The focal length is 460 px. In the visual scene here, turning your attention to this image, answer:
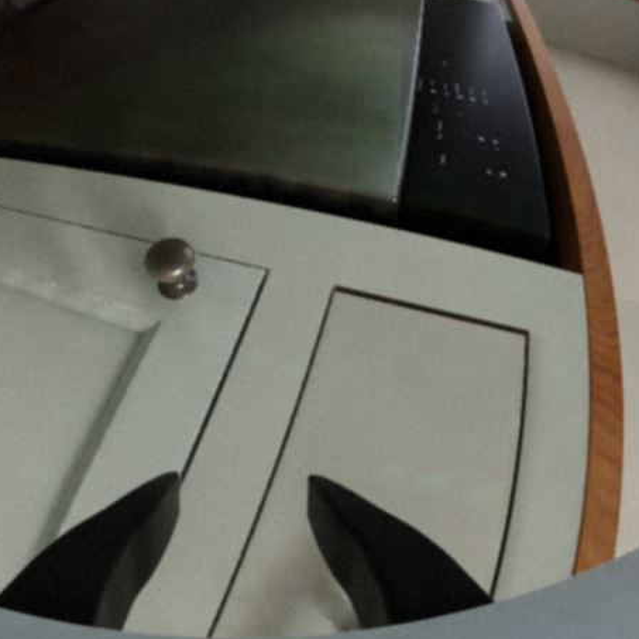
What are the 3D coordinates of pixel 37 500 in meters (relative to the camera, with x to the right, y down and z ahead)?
(-0.151, 0.107, 0.209)

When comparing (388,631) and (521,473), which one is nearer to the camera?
(388,631)

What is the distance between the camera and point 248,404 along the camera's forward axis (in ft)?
0.783

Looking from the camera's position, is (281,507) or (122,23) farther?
(122,23)

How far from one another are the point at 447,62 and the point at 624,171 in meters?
1.483

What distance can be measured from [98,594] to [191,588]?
143 mm

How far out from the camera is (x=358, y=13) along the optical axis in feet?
1.573

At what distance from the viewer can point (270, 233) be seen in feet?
0.975

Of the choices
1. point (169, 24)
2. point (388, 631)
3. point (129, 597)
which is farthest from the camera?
point (169, 24)

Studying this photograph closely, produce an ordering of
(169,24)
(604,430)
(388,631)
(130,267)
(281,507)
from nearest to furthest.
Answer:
(388,631)
(281,507)
(604,430)
(130,267)
(169,24)

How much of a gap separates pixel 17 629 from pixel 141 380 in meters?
0.206

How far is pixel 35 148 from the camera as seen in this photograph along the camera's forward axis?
348mm

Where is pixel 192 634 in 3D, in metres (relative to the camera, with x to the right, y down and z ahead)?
(-0.052, 0.152, 0.177)

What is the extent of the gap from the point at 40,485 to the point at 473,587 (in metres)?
0.233

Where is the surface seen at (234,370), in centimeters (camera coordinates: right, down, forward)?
(-4.6, 2.8, 24.8)

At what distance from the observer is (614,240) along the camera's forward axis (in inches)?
49.43

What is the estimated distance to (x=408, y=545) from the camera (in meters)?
0.097

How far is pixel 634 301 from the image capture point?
1.143 metres

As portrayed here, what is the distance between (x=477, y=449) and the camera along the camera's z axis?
0.232m

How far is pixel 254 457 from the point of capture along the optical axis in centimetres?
22.5

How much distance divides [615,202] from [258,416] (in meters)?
1.604

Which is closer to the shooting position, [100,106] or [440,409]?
[440,409]

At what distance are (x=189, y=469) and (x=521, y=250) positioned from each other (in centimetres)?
26.6
